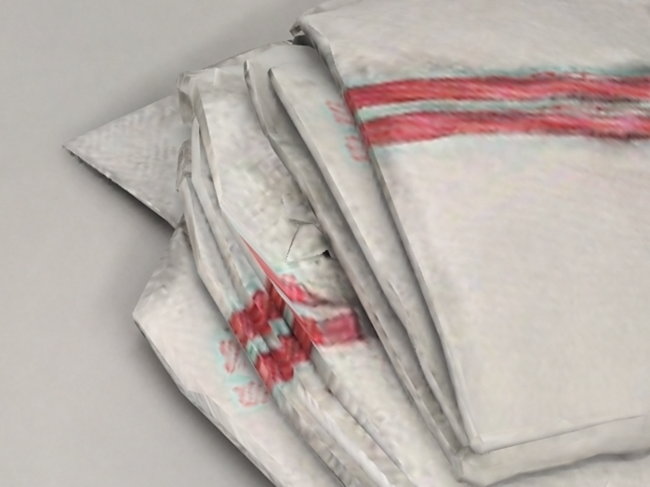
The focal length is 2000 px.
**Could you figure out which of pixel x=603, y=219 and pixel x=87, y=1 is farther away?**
pixel x=87, y=1

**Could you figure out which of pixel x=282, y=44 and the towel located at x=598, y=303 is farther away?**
pixel x=282, y=44

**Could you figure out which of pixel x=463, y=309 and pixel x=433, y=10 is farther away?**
pixel x=433, y=10

